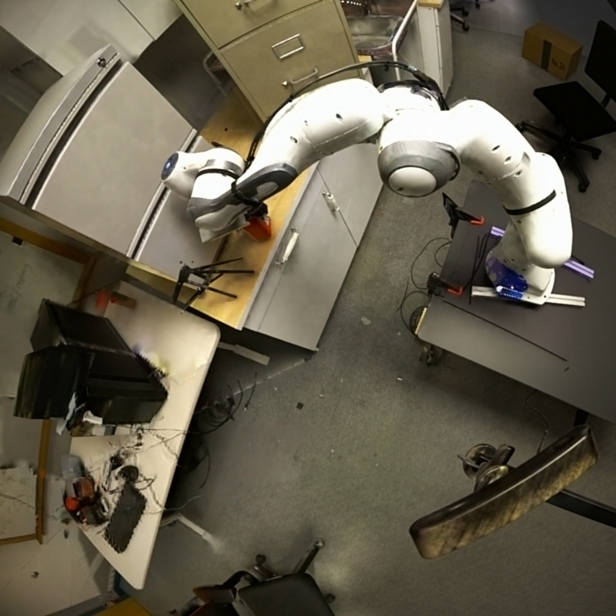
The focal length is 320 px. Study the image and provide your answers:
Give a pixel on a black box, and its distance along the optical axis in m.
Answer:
[52, 391], 0.741 m

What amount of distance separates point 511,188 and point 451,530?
0.48m

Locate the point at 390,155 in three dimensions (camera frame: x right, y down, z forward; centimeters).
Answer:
(11.1, -20.7, 39.0)

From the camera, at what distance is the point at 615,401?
629 mm

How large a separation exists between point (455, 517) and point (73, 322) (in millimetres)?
1436

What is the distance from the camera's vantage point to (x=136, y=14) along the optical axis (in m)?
0.73

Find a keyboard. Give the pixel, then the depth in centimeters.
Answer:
(129, 511), 111.7 centimeters

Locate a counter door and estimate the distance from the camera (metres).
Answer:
[323,231], 1.280 metres

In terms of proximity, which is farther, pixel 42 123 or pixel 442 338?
pixel 442 338

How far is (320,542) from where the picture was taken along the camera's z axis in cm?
144.9

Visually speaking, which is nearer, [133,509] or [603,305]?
[603,305]

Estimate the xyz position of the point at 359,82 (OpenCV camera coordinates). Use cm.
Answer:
(7.2, -31.4, 36.4)

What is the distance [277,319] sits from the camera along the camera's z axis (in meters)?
1.19

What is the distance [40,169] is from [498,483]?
80.6cm

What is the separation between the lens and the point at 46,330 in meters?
1.01

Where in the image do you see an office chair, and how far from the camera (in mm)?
(292, 598), 1027 mm

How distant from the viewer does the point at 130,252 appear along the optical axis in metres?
0.68

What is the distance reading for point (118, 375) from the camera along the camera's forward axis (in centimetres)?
102.7

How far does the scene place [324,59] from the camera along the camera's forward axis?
0.78 metres

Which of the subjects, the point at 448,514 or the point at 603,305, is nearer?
the point at 448,514

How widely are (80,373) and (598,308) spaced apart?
5.439ft
